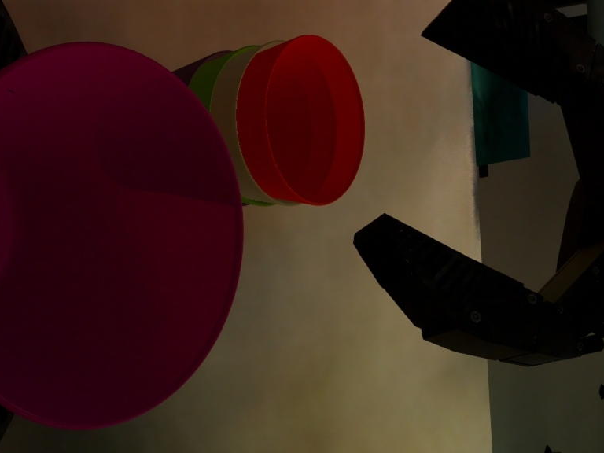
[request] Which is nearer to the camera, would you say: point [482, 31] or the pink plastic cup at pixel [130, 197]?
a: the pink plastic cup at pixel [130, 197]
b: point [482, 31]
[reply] a
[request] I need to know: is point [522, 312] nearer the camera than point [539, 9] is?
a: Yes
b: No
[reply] a
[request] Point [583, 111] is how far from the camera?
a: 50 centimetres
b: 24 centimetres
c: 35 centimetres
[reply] c
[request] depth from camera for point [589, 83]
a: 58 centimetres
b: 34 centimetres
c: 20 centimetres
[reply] b
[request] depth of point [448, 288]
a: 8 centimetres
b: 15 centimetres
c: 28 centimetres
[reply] c
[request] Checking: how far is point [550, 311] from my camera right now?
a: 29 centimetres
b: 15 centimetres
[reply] a
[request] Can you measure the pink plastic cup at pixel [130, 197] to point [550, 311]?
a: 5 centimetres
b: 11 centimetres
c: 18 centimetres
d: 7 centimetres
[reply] c
